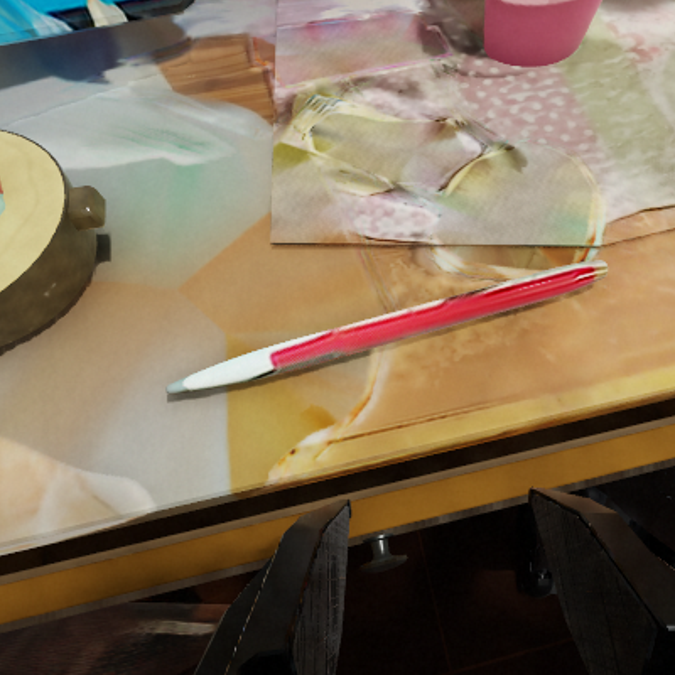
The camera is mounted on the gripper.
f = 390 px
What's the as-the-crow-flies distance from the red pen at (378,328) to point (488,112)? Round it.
5 inches
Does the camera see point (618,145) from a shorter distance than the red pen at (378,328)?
no
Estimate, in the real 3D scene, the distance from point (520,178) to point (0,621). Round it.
10 inches
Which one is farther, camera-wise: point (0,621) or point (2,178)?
point (2,178)
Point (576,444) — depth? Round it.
6 inches
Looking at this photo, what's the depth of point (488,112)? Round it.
8 inches
